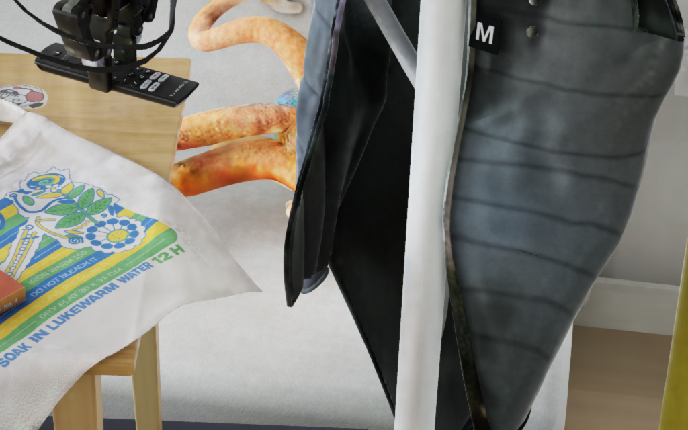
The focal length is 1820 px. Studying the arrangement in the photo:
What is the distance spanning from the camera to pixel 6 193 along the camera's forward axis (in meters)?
1.570

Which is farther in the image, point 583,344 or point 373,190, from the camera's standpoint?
point 583,344

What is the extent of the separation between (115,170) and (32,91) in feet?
0.599

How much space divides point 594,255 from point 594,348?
4.711 feet

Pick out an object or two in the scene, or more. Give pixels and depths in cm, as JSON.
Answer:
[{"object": "remote control", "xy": [145, 89], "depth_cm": 161.5}]

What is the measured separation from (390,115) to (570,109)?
38.2 cm

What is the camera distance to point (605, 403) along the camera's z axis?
2.864 m

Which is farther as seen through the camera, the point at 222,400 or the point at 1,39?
the point at 222,400

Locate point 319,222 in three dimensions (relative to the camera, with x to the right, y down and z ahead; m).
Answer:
(-0.024, 0.008, 1.785)

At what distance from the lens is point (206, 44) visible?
96.25 inches

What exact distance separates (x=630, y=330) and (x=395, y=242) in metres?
1.211

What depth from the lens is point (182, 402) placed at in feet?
7.302

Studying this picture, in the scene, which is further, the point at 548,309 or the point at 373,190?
the point at 373,190

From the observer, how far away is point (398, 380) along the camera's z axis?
5.559 feet

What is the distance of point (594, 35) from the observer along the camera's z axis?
1.465 metres

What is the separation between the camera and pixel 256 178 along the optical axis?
7.957 feet

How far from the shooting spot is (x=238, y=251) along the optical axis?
243.7 cm

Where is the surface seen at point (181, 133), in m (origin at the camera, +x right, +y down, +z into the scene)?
(-0.211, -0.106, 2.356)
